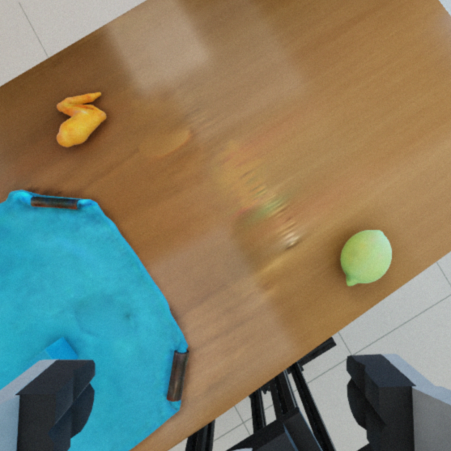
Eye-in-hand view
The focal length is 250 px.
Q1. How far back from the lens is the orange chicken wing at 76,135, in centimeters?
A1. 27.5

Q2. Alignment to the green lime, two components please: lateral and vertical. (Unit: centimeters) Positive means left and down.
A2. [-13.3, -0.8]

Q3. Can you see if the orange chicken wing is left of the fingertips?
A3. Yes.

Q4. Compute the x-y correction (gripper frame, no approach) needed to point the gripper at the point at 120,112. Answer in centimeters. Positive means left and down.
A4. [13.1, -17.4]

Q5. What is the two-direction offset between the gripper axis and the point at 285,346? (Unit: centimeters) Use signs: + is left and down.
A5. [-6.5, 9.9]

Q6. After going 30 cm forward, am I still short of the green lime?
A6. No.

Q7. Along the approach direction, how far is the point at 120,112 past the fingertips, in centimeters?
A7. 21.4

